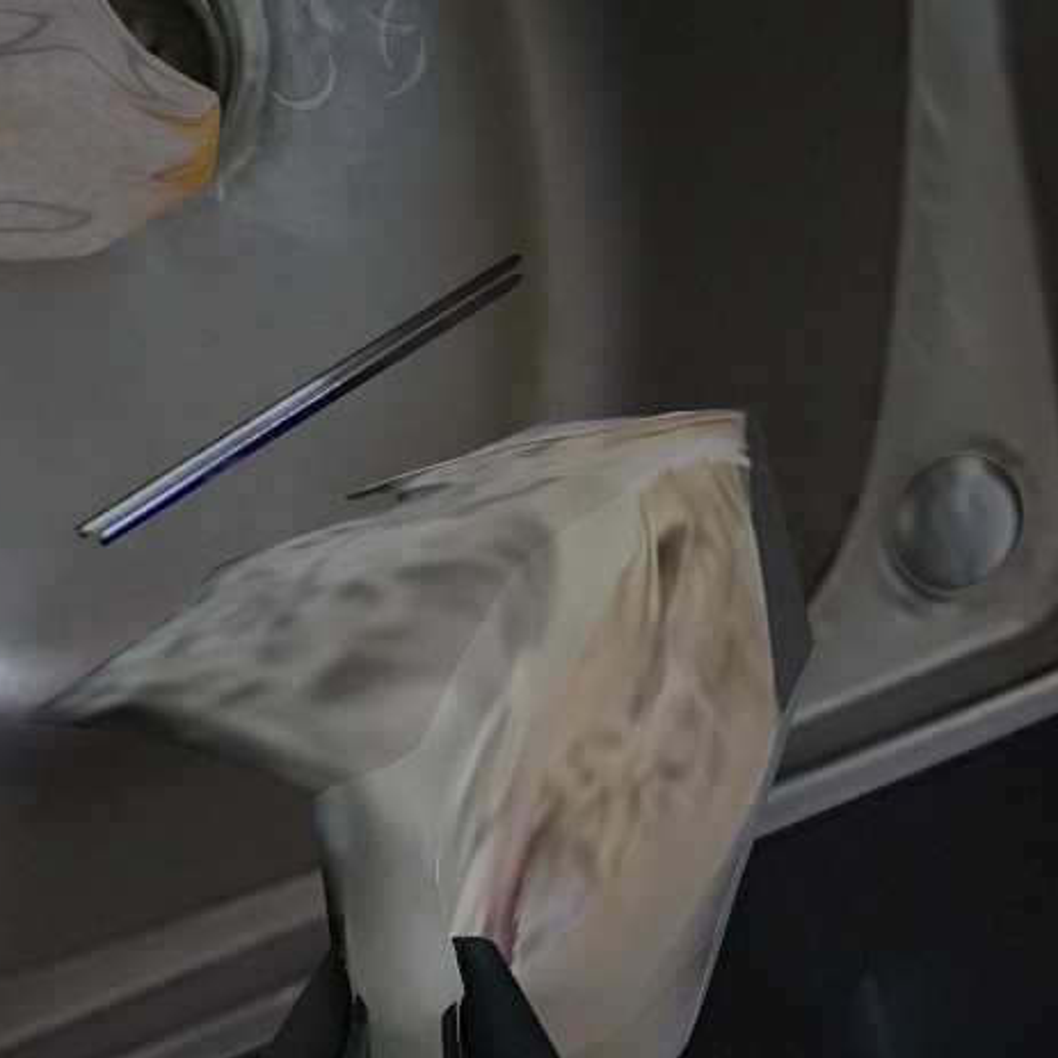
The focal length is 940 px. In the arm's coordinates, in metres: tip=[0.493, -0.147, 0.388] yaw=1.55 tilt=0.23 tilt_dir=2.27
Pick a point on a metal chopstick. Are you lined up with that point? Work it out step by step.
Metal chopstick: pixel (394, 353)
Spot straight below the gripper: (279, 516)
Gap right in the image ≈ 0.052 m
Gap up in the image ≈ 0.064 m
Image right, in the arm's axes = (cos(yaw), sin(yaw)) = (cos(1.55), sin(1.55)) = (0.021, 1.000)
Image up, in the arm's axes = (-sin(yaw), cos(yaw)) = (-1.000, 0.021)
Move = gap right * image right + gap up * image up = 0.052 * (0.021, 1.000) + 0.064 * (-1.000, 0.021) = (-0.063, 0.053) m
New position = tip + move = (0.493, -0.147) + (-0.063, 0.053) = (0.430, -0.094) m
Length of the move = sqrt((-0.063)^2 + 0.053^2) = 0.082 m
Lined up (within 0.02 m)? 0.082 >= 0.02, so no
